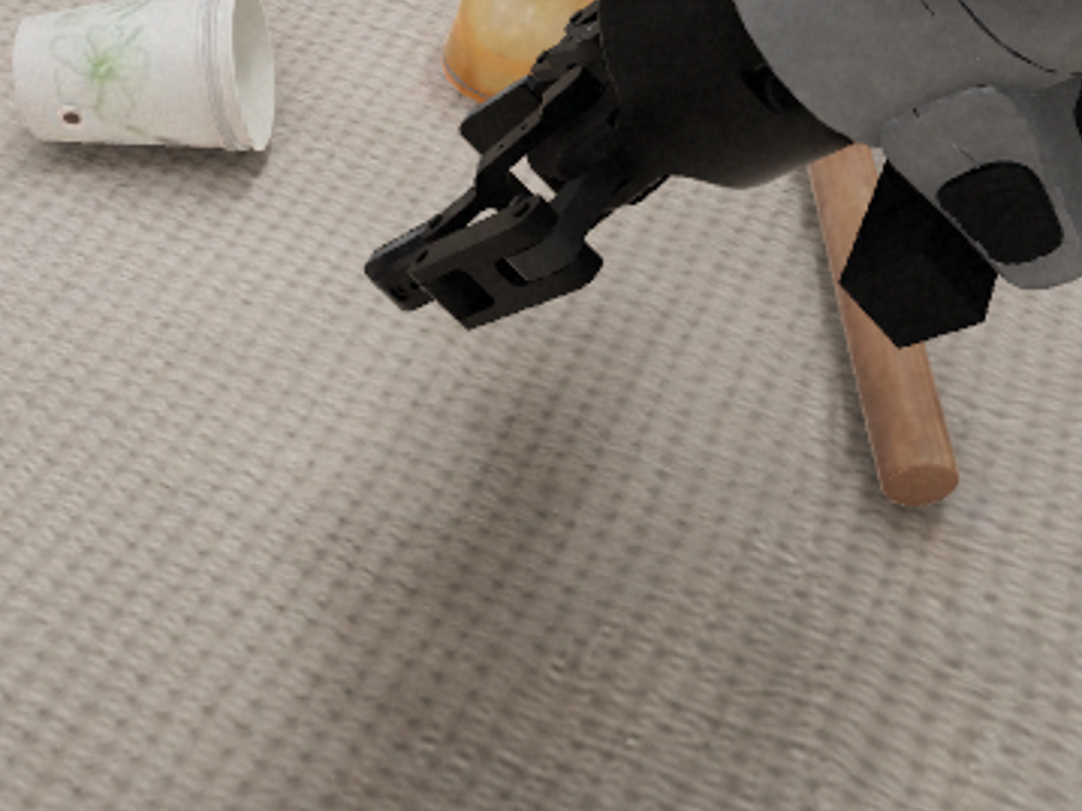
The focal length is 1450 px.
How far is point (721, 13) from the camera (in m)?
0.34
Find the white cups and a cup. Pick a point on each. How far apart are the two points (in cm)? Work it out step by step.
White cups: at (155, 85), depth ~ 57.2 cm
Cup: at (251, 46), depth ~ 62.8 cm
Difference across the image ~ 3.9 cm
Depth difference = 62.8 - 57.2 = 5.6 cm
Distance = sqrt(difference across the image**2 + depth difference**2) = sqrt(3.9**2 + 5.6**2) = 6.8 cm
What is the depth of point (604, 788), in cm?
42.7
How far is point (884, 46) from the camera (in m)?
0.31
